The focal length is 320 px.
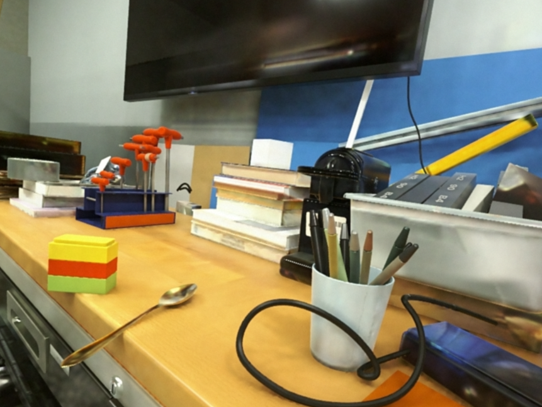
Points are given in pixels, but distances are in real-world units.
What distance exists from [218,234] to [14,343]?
0.415m

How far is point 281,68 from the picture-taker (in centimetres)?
99.8

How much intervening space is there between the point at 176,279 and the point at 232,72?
0.886 meters

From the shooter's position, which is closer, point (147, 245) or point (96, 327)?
point (96, 327)

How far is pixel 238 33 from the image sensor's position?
1122mm

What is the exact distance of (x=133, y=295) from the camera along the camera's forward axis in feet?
1.289

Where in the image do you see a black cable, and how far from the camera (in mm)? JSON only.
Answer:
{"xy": [284, 302], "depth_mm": 266}

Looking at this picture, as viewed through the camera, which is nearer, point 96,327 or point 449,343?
point 449,343

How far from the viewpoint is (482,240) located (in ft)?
1.124

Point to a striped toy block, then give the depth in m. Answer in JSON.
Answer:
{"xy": [86, 249], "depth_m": 0.380}

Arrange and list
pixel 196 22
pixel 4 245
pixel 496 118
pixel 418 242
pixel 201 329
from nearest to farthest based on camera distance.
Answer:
pixel 201 329 < pixel 418 242 < pixel 4 245 < pixel 496 118 < pixel 196 22

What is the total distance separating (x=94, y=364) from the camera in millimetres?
350

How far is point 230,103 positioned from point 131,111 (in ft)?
2.974

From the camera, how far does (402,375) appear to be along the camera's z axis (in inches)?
10.83

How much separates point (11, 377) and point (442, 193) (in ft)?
2.552

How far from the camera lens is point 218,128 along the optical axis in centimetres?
149.9

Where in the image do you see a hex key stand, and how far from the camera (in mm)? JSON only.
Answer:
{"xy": [124, 212], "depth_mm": 774}

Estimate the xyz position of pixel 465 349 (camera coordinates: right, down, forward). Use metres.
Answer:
(0.173, 0.130, 0.269)

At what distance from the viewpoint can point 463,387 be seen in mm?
245

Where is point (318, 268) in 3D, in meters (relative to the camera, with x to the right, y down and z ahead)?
(0.046, 0.062, 0.300)
